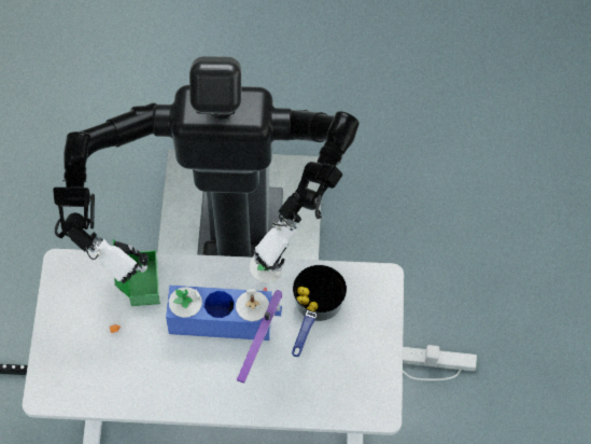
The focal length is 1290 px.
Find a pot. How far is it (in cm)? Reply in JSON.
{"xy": [332, 281], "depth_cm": 426.0}
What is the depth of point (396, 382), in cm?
412.0
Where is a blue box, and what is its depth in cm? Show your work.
Pixel: (225, 323)
Opposite edges: (168, 332), (270, 336)
Apparent size = sqrt((270 - 168)^2 + (336 - 332)^2) = 102 px
Physical size: about 33.0 cm
Distance from the camera = focal length * physical size / apparent size = 1290 * 33.0 / 102 = 417.4 cm
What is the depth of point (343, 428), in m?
4.05
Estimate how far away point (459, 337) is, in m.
4.99
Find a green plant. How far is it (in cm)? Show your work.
Pixel: (192, 300)
Opposite edges: (169, 305), (201, 299)
Apparent size = sqrt((201 - 169)^2 + (305 - 299)^2) = 33 px
Physical size: about 10.4 cm
Distance from the camera = focal length * physical size / apparent size = 1290 * 10.4 / 33 = 406.5 cm
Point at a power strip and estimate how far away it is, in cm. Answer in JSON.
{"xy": [418, 354], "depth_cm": 492.3}
